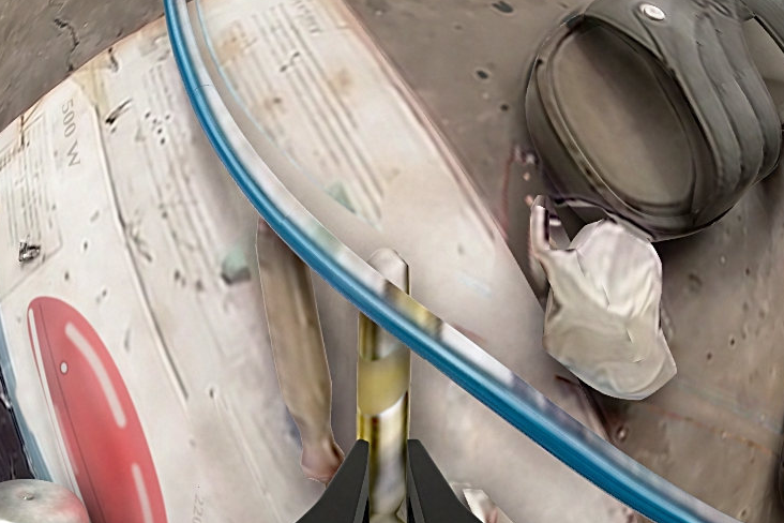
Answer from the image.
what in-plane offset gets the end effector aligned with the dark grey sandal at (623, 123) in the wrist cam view Shift 7.8 centimeters to the right and 8.7 centimeters up.
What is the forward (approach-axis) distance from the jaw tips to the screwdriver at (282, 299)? 2.3 centimeters ahead.
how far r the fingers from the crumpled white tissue I'd put it at 7.7 centimeters.
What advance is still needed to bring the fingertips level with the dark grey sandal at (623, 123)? That'd be 5.0 centimeters.
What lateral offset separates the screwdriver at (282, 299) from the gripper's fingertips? Around 2.9 centimeters to the left.
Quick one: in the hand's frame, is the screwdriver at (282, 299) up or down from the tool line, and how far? 3.5 centimeters up relative to the gripper axis.
